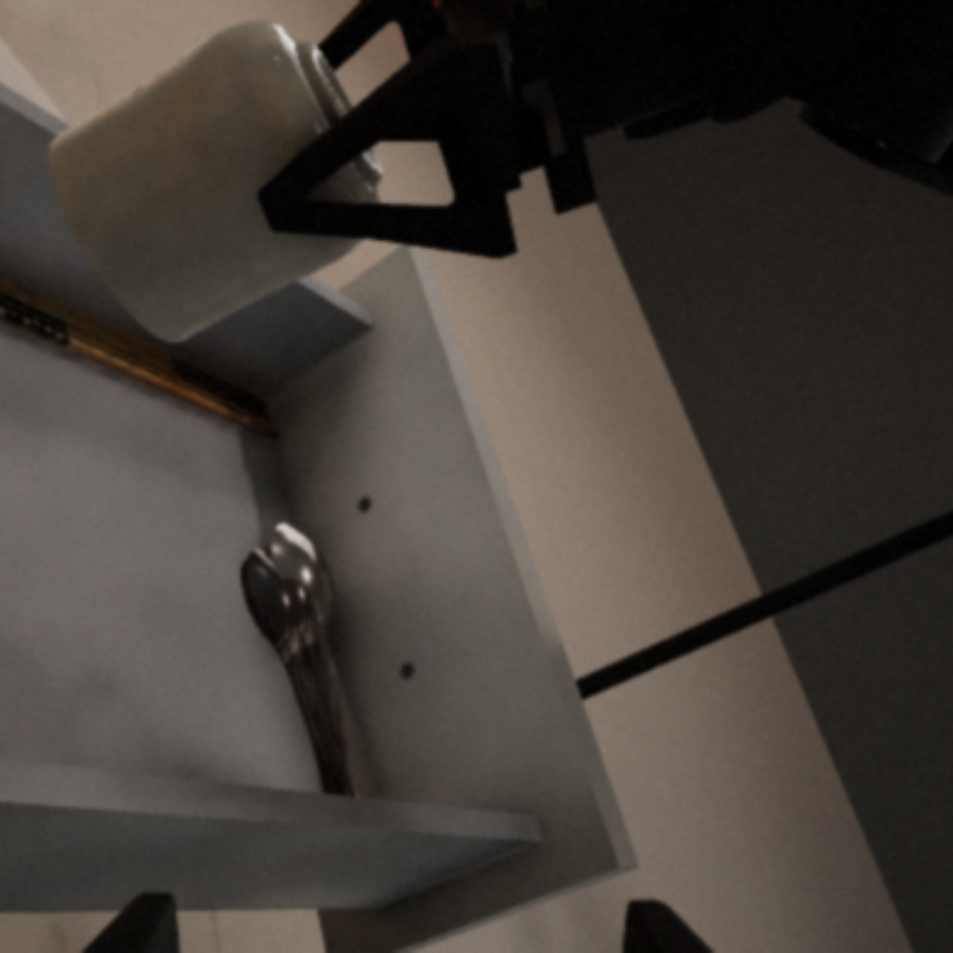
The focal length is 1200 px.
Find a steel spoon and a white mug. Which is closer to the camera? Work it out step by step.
Steel spoon: pixel (274, 589), depth ≈ 62.4 cm
White mug: pixel (130, 212), depth ≈ 38.5 cm
Comparison: 38.5 < 62.4
Closer to the camera: white mug
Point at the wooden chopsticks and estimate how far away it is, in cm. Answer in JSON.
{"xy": [150, 366], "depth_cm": 64.7}
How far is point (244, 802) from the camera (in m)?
0.399
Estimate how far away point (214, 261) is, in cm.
39.3
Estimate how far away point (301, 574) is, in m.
0.636
